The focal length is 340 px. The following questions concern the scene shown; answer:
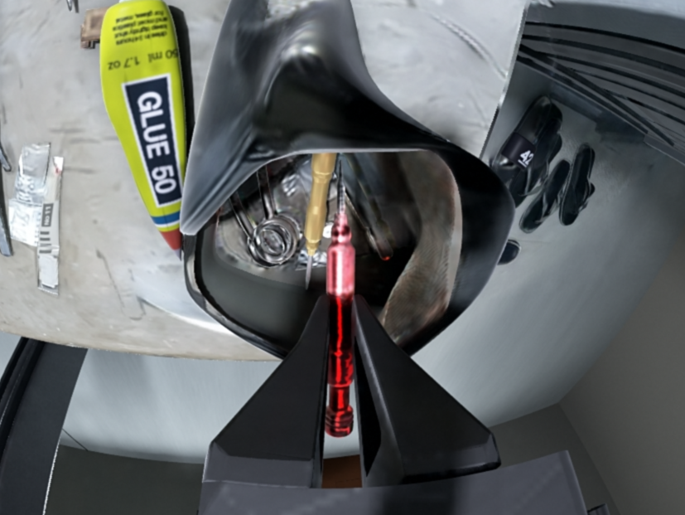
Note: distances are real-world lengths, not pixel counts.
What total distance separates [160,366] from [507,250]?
1.270 m

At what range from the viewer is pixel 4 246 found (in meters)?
0.137

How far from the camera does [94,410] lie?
1157mm

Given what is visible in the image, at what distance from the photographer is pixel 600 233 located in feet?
3.779

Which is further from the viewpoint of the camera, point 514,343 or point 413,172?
point 514,343

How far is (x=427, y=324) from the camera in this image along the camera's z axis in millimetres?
132

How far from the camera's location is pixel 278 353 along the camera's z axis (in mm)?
163

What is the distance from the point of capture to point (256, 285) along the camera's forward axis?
7.51 inches

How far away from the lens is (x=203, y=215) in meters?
0.103

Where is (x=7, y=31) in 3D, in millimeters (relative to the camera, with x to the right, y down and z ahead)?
(-164, -110, 78)

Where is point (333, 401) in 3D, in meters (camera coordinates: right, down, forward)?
(-0.003, 0.059, 0.129)

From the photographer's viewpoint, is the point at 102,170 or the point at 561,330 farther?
the point at 561,330

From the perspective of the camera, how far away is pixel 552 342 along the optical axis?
1.591 metres

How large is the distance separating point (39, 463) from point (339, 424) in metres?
0.566

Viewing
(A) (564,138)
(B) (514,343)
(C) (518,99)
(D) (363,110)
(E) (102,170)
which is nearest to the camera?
(D) (363,110)

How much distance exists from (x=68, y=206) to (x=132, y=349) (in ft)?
0.398

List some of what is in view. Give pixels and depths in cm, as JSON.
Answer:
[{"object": "metal scissors", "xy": [269, 225], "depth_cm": 17.3}, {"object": "yellow glue tube", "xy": [141, 126], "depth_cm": 11.6}]

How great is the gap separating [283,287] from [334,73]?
0.148 meters
